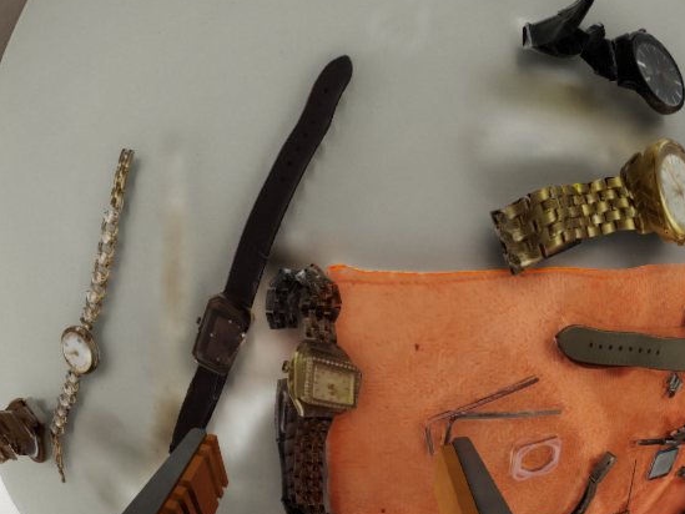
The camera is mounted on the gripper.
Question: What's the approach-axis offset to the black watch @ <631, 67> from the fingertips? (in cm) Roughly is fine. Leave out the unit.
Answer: 6

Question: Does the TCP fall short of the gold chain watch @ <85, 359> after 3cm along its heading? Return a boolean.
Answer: true

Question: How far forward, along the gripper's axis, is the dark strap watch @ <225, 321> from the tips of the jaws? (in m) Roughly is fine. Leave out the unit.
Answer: 0.05

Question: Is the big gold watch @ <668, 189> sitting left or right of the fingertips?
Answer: right

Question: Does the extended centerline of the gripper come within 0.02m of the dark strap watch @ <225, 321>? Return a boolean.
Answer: false

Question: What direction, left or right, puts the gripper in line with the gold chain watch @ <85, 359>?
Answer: left

